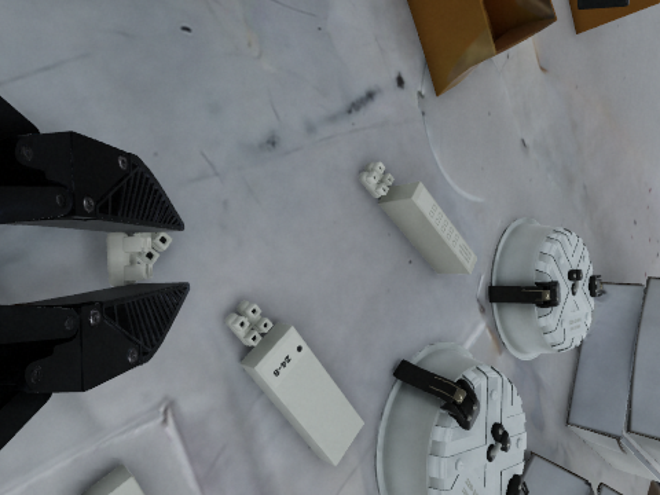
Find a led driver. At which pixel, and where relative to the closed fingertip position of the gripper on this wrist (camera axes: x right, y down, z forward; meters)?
(271, 363), offset (0.042, 0.064, 0.063)

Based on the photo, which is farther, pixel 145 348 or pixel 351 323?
pixel 351 323

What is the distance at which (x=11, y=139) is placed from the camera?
4.08 inches

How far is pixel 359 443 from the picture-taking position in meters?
0.325

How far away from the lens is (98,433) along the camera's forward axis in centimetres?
21.5

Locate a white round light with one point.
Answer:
[557,281]

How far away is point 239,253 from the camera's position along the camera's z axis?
10.51 inches

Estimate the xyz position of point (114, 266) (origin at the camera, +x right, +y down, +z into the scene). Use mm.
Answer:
(-89, 8, 181)

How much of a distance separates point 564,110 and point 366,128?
0.390 meters

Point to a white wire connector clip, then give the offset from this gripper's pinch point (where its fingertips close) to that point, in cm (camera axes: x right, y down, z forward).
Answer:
[120,253], offset (-1.1, -0.2, -1.1)

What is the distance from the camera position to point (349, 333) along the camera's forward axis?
32.2 cm

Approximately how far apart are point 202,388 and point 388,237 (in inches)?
7.14

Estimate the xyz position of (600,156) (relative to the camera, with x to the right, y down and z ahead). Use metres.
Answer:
(0.417, -0.141, 0.666)

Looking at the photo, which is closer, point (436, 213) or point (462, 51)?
point (436, 213)

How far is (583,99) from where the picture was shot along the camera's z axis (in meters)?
0.631

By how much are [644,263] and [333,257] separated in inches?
29.45

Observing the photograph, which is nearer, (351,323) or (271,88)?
(271,88)

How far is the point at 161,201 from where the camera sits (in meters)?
0.176

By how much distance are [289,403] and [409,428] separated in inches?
4.47

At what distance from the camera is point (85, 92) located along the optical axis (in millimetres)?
216
